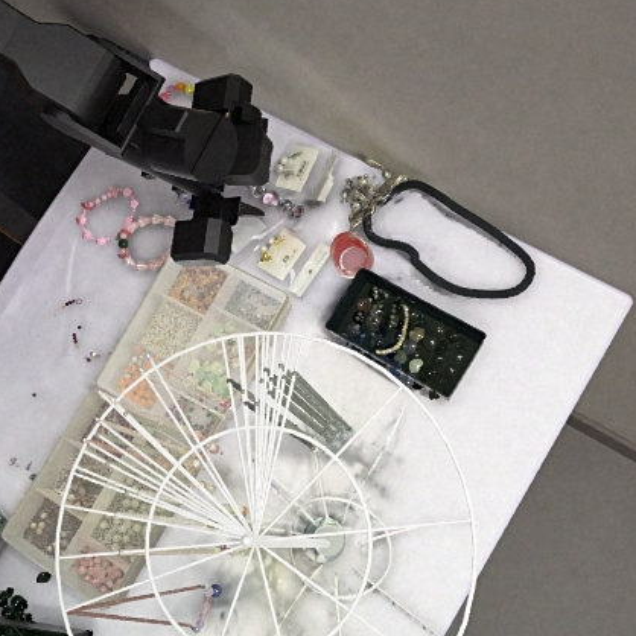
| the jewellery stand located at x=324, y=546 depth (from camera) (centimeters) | 74.2 |
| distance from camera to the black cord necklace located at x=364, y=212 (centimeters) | 87.5 |
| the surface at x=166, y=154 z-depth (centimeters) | 68.1 |
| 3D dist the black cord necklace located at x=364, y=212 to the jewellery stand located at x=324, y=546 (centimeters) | 34.0 |
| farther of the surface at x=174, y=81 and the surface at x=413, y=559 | surface at x=174, y=81 |
